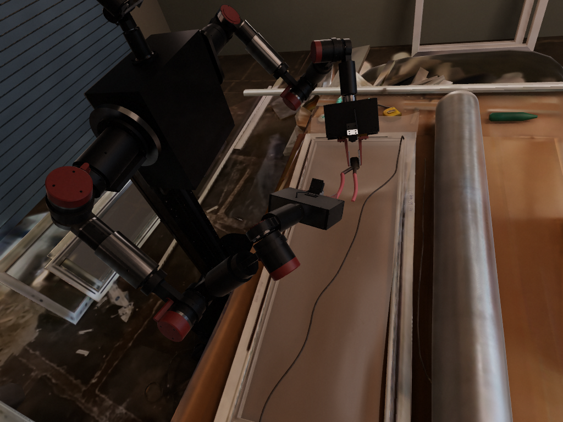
<question>The long white profile at column 516, row 85 or the spot at column 146, row 387: which one is nearer the camera?</question>
<answer>The long white profile at column 516, row 85</answer>
<question>Need depth of the grey roll at column 467, row 231 from the camera. (Unit: inches)</question>
<answer>30.9 inches</answer>
<question>Which is closer: the spot at column 396, row 315, the spot at column 528, row 109?</question>
<answer>The spot at column 396, row 315</answer>
<question>What's the z-distance of the spot at column 428, row 194 from the camera? (Unit: inches)</question>
<answer>40.3 inches</answer>
<question>Tell me how far into the scene the spot at column 219, row 387 sits, measured from the camera. (Unit: inches)</question>
<answer>30.9 inches</answer>
<question>what is distance of the spot at column 500, row 129 to the camera
(Unit: inches)</question>
<answer>44.9 inches</answer>
<question>How far does the camera sit from the spot at column 520, row 183? (Unit: inches)</question>
<answer>38.5 inches</answer>
